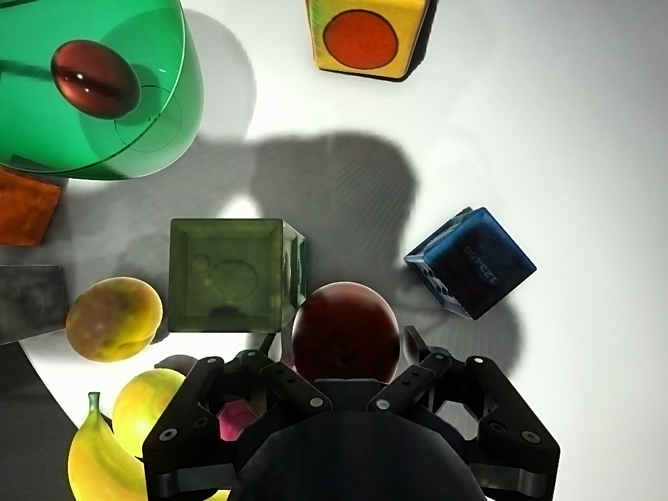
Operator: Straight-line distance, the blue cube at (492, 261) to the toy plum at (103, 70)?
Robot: About 30.3 centimetres
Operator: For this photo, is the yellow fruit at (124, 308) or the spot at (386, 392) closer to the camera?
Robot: The spot at (386, 392)
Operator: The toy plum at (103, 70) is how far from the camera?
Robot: About 20.1 centimetres
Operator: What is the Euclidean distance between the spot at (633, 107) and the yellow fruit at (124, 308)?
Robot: About 43.5 centimetres
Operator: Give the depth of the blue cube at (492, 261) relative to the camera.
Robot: About 18.5 centimetres
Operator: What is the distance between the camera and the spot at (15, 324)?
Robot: About 20.2 centimetres
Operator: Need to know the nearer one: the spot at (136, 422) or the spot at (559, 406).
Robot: The spot at (136, 422)
